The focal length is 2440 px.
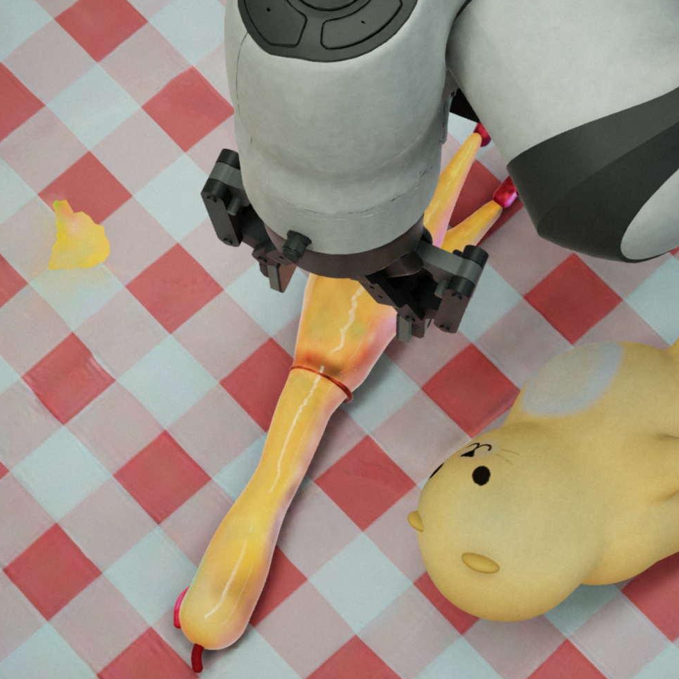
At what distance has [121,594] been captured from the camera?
133.3cm

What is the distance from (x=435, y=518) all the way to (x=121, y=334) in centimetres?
25.8

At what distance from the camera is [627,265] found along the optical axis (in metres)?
1.392

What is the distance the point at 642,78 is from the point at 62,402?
546mm

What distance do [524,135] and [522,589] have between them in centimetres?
33.4

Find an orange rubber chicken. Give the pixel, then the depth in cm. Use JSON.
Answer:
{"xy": [331, 349], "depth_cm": 132.1}

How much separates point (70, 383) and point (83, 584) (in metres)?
0.116

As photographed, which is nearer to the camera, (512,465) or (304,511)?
(512,465)

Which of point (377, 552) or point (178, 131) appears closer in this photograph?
point (377, 552)

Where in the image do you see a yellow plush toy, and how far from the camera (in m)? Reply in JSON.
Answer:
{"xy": [574, 443], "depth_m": 1.234}

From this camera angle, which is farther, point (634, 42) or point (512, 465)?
point (512, 465)

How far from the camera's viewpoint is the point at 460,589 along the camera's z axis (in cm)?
121.5

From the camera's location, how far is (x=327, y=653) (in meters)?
1.319

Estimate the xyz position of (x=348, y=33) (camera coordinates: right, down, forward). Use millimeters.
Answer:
(3, -113, 898)

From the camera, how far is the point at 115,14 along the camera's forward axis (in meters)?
1.454

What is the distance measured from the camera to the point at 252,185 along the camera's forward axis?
1034mm

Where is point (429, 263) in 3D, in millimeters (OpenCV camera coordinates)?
(41, -35, 1123)

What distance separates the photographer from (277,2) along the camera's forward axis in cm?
90.6

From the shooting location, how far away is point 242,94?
3.117 feet
